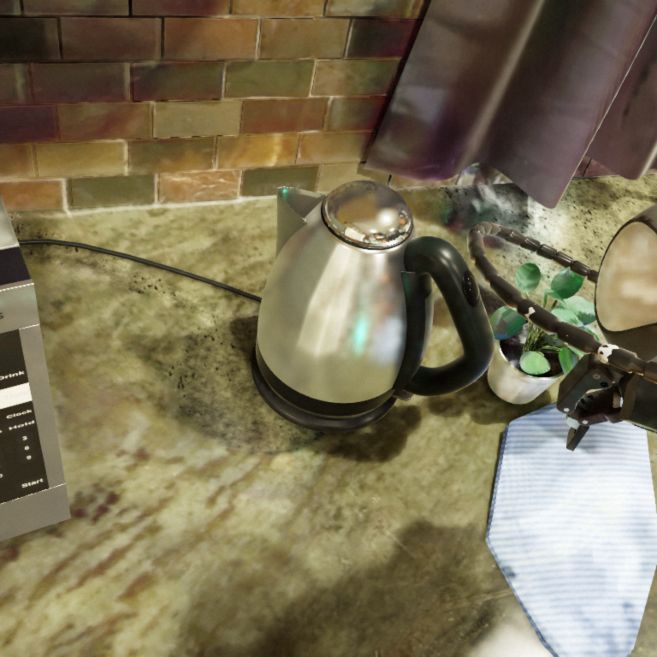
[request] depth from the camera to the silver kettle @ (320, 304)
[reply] 724 millimetres
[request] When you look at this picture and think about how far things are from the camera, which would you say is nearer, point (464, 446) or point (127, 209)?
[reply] Point (464, 446)
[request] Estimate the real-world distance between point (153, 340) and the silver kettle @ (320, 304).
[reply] 232 millimetres
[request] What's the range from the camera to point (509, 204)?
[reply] 1120 millimetres
